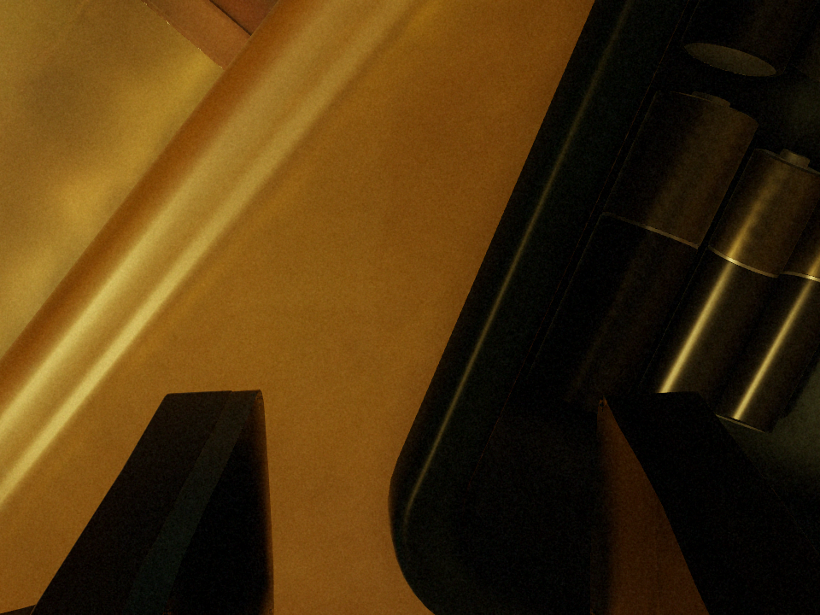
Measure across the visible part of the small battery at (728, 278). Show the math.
Actual size ≈ 1.2 cm
Endpoints: (698, 263), (768, 298)
Size in pixels = √((768 - 698)² + (298 - 263)²) = 78 px
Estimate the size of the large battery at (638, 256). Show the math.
Actual size ≈ 4.9 cm
Endpoints: (570, 404), (713, 95)
Size in pixels = √((713 - 570)² + (404 - 95)²) = 340 px
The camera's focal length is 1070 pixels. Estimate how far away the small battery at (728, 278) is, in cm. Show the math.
Depth = focal length · actual size / size in pixels = 1070 · 1.2 / 78 = 16.5 cm
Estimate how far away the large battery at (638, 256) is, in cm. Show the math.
Depth = focal length · actual size / size in pixels = 1070 · 4.9 / 340 = 15.4 cm
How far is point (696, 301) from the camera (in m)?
0.166
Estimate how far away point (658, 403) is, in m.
0.073
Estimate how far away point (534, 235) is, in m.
0.117
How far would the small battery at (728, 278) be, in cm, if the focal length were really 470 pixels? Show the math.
Depth = focal length · actual size / size in pixels = 470 · 1.2 / 78 = 7.2 cm
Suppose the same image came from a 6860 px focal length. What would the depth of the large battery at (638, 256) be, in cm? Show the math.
Depth = focal length · actual size / size in pixels = 6860 · 4.9 / 340 = 98.9 cm
